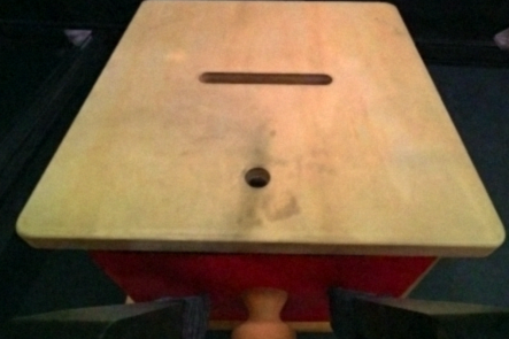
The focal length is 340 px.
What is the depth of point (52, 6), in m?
0.355
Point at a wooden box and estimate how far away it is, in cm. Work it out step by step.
Position in the image: (310, 153)
Endpoints: (70, 249), (428, 74)
Apparent span = √((428 - 70)² + (249 - 74)²) = 398 px
True span ≈ 15.2 cm
Depth = focal length × true span / apparent span = 340 × 15.2 / 398 = 13.0 cm
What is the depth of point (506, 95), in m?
0.308
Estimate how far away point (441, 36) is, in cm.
34.8
